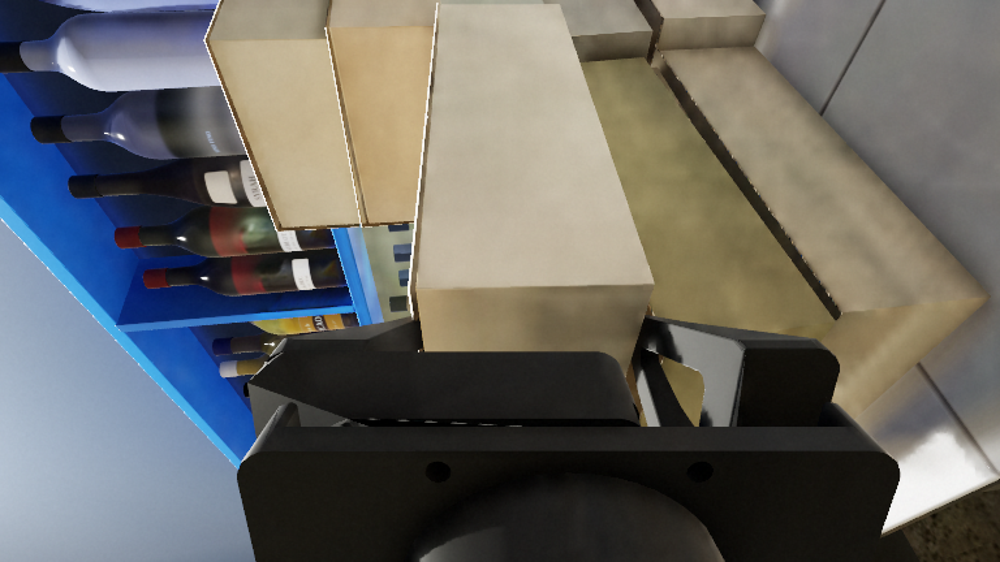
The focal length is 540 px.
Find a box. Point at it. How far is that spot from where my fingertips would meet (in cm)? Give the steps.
Where the fingertips would meet: at (530, 331), depth ≈ 18.8 cm
Box: at (580, 272), depth ≈ 15.6 cm
Forward = object depth - fingertip depth = 15.6 - 18.8 = -3.2 cm
Right of the fingertips ≈ 1.2 cm
Down from the fingertips ≈ -2.0 cm
Distance = √(forward² + right² + down²) = √((-3.2)² + 1.2² + (-2.0)²) = 4.0 cm
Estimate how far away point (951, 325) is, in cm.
23.8
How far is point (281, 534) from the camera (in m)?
0.088
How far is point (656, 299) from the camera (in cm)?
21.6
